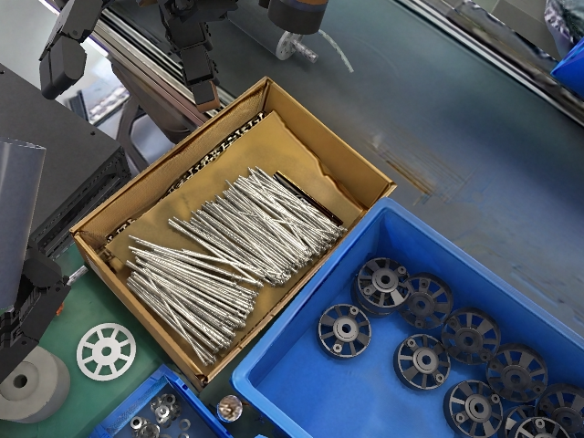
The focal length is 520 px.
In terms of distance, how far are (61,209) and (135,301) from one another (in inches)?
17.36

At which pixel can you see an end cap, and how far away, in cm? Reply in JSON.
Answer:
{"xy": [456, 421], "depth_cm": 67.6}

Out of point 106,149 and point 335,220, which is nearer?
point 335,220

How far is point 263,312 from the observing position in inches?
27.77

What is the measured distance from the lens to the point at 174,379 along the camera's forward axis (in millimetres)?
619

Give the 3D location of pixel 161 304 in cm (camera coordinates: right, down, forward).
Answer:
(-16.7, 11.0, 67.2)

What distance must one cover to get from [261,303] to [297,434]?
0.21 meters

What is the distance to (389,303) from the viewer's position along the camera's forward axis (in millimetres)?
731

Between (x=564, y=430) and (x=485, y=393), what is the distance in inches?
3.98

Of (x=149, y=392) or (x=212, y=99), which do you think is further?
(x=149, y=392)

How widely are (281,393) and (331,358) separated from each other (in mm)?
83

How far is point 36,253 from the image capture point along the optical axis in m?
0.42

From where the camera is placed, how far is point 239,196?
735 millimetres

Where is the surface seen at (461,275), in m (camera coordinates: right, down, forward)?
(0.211, 0.070, 0.653)

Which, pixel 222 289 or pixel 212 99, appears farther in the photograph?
pixel 222 289

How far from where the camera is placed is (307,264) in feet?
2.39

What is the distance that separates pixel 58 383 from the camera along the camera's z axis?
2.032 feet

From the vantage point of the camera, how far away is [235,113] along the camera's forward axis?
77.8cm
